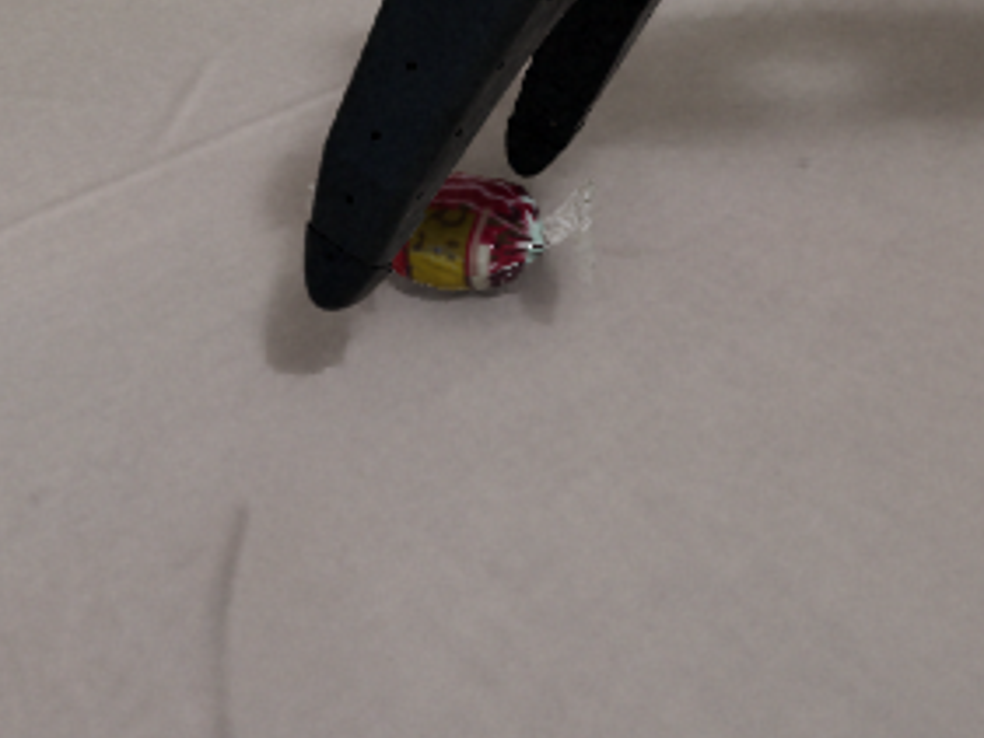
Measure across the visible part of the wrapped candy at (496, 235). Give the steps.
True size ≈ 2.1 cm
Endpoints: (494, 286), (500, 178)
Size in the image = √((500 - 494)² + (286 - 178)²) = 108 px
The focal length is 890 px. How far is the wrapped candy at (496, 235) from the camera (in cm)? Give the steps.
Depth = focal length · true size / size in the image = 890 · 2.1 / 108 = 17.3 cm
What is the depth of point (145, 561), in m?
0.130
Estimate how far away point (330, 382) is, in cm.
15.5
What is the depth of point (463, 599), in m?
0.119
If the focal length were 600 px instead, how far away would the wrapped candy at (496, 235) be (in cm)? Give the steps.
Depth = focal length · true size / size in the image = 600 · 2.1 / 108 = 11.7 cm
